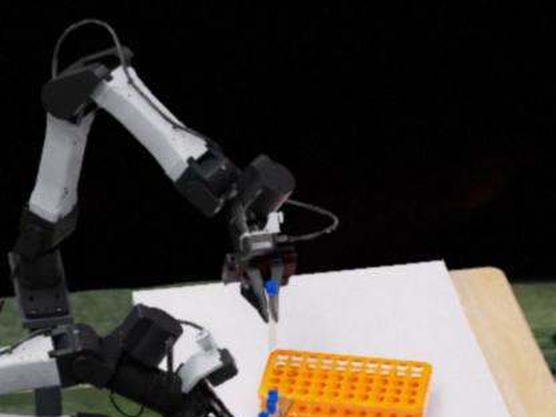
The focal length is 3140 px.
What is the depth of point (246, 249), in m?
4.459
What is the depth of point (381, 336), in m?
4.754
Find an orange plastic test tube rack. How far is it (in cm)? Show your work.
Position in the image: (332, 405)
Endpoints: (260, 382), (428, 398)
Span in pixels = sqrt((428 - 260)**2 + (398 - 382)**2) = 169 px
Actual span ~ 24.5 cm
Depth = focal length * actual span / span in pixels = 3140 * 24.5 / 169 = 455.2 cm
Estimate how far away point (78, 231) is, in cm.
591.4
